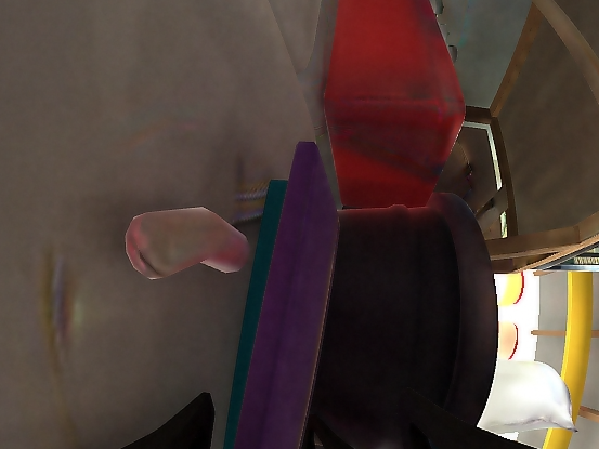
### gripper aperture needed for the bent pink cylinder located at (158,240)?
Looks like 1.5 cm.

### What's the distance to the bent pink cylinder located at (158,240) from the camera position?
I'd estimate 5.5 cm.

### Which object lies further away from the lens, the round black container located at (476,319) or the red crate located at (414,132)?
The more distant is the red crate.

